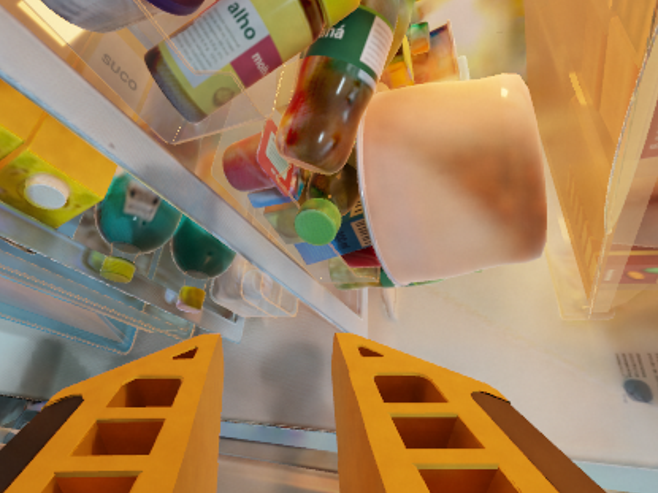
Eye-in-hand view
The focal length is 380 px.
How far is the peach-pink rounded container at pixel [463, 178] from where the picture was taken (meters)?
Depth: 0.246m.
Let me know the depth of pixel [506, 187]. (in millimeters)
Its depth is about 241mm.
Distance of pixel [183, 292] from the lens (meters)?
Around 0.434m.
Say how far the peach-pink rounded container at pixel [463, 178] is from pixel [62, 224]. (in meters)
About 0.352m.
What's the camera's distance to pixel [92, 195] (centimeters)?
That's 31.9cm.
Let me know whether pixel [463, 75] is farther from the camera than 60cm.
no
